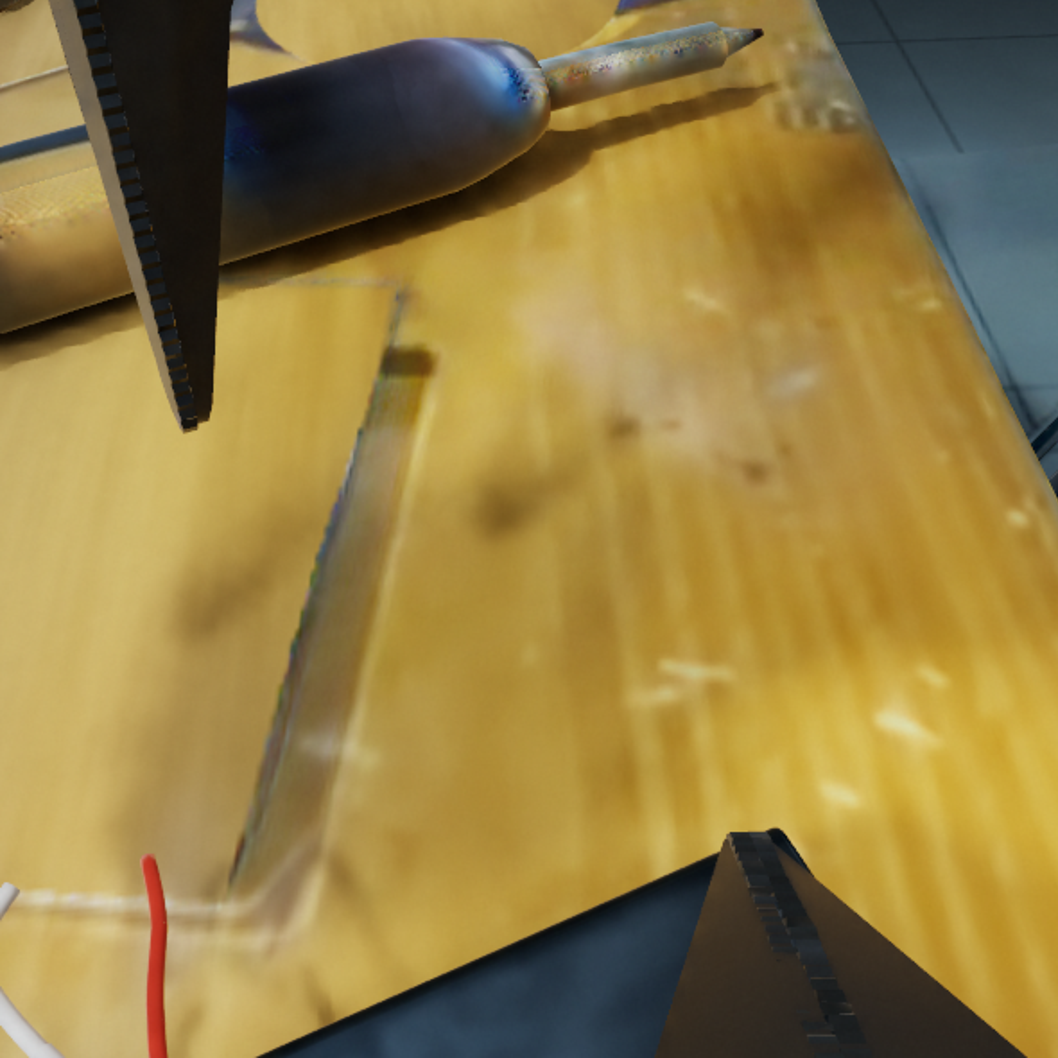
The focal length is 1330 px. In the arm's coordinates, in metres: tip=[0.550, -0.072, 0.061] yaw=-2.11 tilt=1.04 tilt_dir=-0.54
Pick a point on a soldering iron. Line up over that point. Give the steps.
Soldering iron: pixel (305, 162)
Spot straight below the gripper: (720, 927)
Gap right in the image ≈ -0.042 m
Gap up in the image ≈ 0.108 m
Image right, in the arm's axes = (cos(yaw), sin(yaw)) = (cos(-2.11), sin(-2.11)) = (-0.513, -0.858)
Image up, in the arm's axes = (-sin(yaw), cos(yaw)) = (0.858, -0.513)
Move = gap right × image right + gap up × image up = -0.042 × (-0.513, -0.858) + 0.108 × (0.858, -0.513) = (0.114, -0.019) m
Goal = tip + move = (0.550, -0.072) + (0.114, -0.019) = (0.664, -0.091) m
Distance to move = √(0.114² + (-0.019)²) = 0.116 m
Lined up before the move (within 0.02 m)? 0.116 ≥ 0.02, so no
